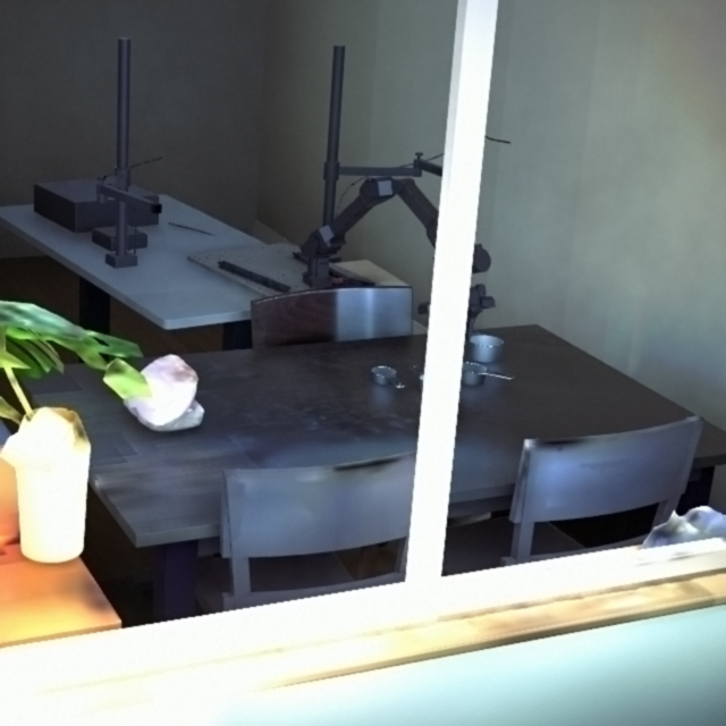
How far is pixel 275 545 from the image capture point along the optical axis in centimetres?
283.0

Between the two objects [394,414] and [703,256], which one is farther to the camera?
[703,256]

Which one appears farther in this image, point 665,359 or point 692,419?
point 665,359

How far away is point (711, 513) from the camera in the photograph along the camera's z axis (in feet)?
8.678

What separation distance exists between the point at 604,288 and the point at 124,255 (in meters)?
1.664

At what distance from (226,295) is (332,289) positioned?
0.955 feet

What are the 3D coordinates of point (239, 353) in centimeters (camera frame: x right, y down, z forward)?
(-29.8, -2.3, 372.4)

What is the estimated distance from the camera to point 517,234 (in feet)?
17.914

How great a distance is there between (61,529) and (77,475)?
3.87 inches

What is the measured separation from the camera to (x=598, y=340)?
507.4 centimetres

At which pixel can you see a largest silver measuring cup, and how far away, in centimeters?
[482,348], 376.6 centimeters

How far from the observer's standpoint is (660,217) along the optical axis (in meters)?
4.720

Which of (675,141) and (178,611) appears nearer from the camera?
(178,611)

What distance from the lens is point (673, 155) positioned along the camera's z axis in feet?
15.224

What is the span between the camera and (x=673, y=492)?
322.9 cm

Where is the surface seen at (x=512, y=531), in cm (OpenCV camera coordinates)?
(34.8, 39.3, 358.3)

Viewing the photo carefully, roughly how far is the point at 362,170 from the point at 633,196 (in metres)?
0.995

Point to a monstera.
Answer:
(57,504)

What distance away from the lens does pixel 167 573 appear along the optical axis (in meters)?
2.865

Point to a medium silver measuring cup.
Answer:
(479,373)
